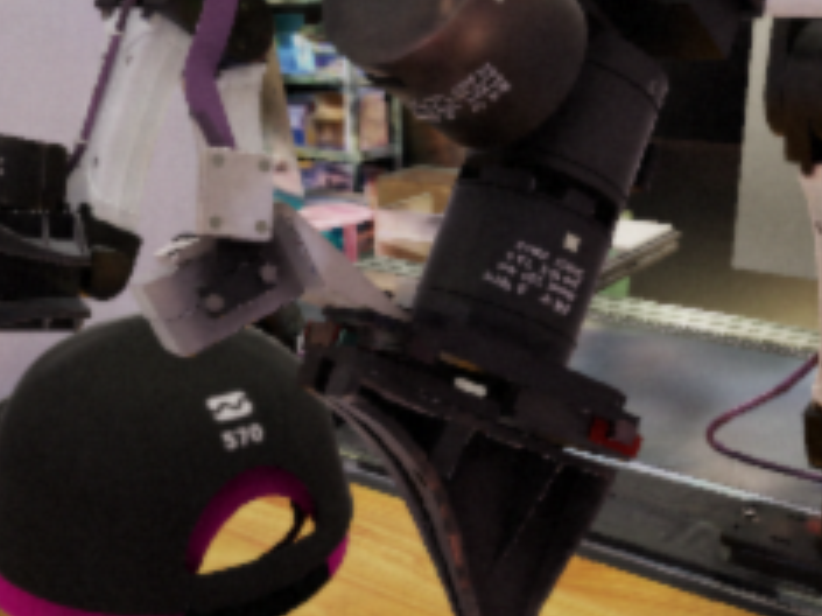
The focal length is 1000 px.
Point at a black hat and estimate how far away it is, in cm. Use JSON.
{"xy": [40, 484], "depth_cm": 42.7}
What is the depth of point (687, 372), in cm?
116.0
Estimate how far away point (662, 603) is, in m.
0.743
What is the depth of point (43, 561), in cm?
43.1
